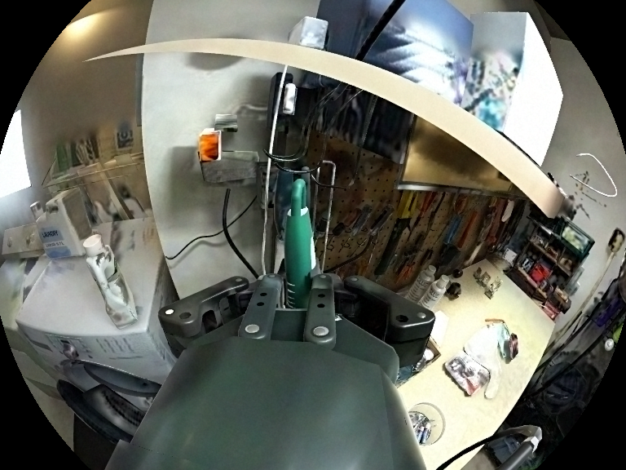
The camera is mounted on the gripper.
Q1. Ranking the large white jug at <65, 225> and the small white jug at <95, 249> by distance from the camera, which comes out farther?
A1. the large white jug

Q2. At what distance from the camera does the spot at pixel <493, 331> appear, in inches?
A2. 22.0 in

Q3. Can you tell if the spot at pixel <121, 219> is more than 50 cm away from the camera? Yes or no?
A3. yes

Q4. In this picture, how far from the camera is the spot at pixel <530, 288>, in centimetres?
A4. 81.3 cm

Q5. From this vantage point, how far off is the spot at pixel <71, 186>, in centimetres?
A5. 60.1 cm

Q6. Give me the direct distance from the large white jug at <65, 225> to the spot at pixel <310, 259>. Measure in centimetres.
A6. 100.7 cm

